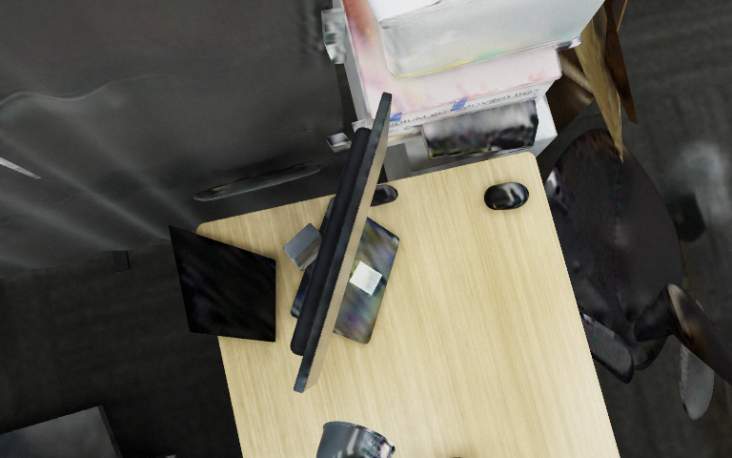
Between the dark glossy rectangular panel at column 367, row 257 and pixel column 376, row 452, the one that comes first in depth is pixel column 376, row 452.
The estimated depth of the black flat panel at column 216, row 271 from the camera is 1.59 meters.
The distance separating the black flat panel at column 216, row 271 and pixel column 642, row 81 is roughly 1.61 meters.
